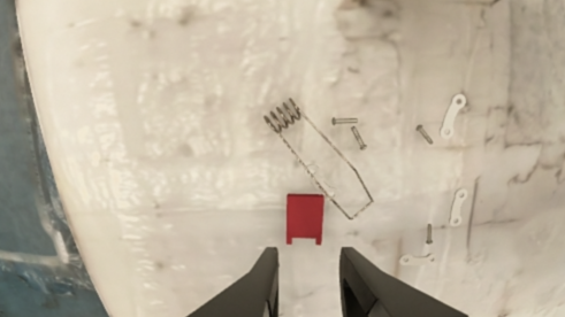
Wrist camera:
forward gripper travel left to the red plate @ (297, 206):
23 millimetres
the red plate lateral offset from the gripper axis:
left 5 millimetres
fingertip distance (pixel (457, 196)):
80 millimetres
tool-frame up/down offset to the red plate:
up 13 millimetres
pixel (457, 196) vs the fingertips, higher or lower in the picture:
higher
